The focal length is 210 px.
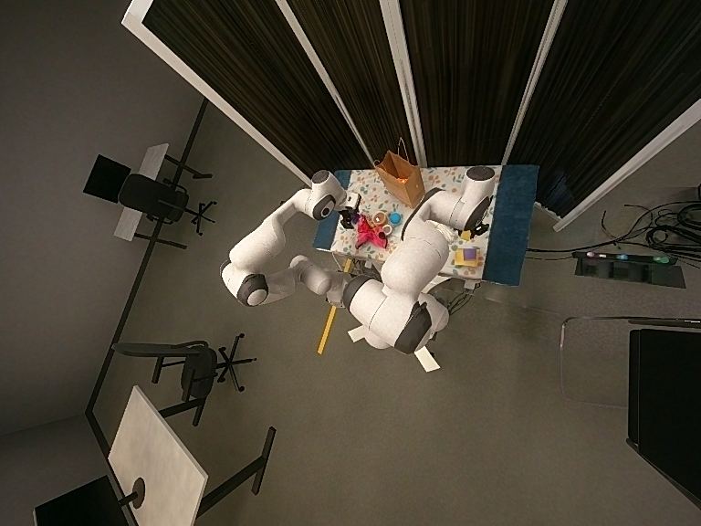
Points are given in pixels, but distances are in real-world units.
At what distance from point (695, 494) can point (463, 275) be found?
2.725ft

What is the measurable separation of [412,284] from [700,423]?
3.153ft

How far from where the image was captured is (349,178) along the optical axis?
1474 mm

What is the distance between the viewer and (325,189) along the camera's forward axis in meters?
0.764

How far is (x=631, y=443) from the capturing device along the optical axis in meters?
0.821

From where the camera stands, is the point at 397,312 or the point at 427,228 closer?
the point at 397,312

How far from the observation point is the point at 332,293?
1.208 m

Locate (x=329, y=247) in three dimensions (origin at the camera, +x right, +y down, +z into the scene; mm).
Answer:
(-147, -103, 1420)

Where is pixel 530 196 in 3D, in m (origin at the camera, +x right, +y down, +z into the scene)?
(0.839, -0.308, 0.965)

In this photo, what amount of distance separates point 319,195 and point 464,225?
1.622 feet

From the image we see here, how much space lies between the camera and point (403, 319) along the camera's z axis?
16.45 inches

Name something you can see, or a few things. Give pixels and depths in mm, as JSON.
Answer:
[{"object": "brown paper bag", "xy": [390, 179], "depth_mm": 1068}]

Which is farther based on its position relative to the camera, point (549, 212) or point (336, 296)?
point (549, 212)

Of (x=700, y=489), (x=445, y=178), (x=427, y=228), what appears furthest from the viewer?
(x=445, y=178)

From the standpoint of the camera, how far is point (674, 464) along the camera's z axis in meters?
0.629

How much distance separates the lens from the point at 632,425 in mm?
844

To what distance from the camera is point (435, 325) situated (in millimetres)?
686

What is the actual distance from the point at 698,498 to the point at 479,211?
38.52 inches
